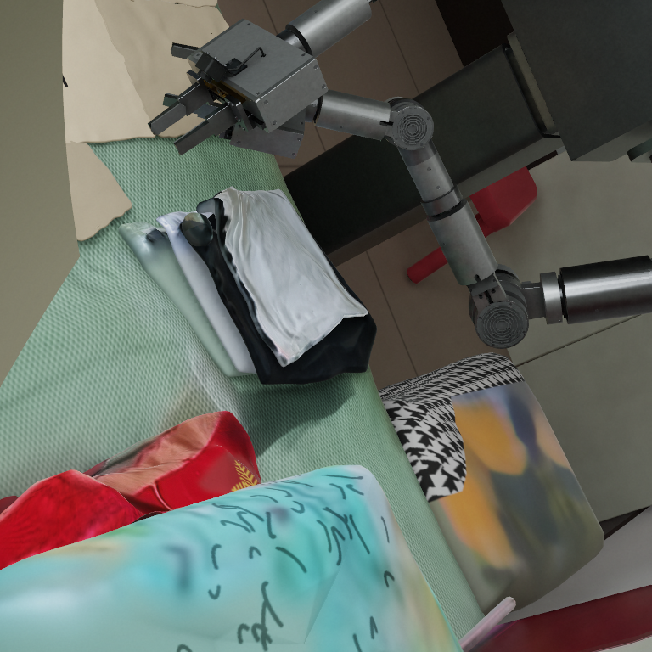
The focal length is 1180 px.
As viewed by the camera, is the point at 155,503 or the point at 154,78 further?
the point at 154,78

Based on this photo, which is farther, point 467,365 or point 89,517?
point 467,365

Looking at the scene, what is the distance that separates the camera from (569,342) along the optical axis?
3014 mm

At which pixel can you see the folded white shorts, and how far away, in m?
[312,301], 1.546 m

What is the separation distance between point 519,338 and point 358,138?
50.3 cm

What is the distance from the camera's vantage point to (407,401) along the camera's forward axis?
179.1 cm

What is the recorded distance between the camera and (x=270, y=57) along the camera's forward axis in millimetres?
1284

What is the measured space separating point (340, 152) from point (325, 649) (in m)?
1.144

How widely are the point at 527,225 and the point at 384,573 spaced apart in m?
2.073

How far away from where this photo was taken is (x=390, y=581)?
1080mm

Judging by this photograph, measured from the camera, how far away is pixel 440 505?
5.584ft

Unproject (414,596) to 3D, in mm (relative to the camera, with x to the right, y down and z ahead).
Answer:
(83, 252, 1104)

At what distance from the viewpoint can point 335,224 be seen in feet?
6.574

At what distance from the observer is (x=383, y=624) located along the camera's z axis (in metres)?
1.039

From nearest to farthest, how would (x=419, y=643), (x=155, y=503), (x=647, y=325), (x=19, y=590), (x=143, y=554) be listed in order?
(x=19, y=590)
(x=143, y=554)
(x=419, y=643)
(x=155, y=503)
(x=647, y=325)

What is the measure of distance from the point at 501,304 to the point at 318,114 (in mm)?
373

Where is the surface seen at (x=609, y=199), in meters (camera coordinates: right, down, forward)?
(0.698, -0.312, 2.911)

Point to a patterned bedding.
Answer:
(500,426)

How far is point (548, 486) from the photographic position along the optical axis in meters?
1.923
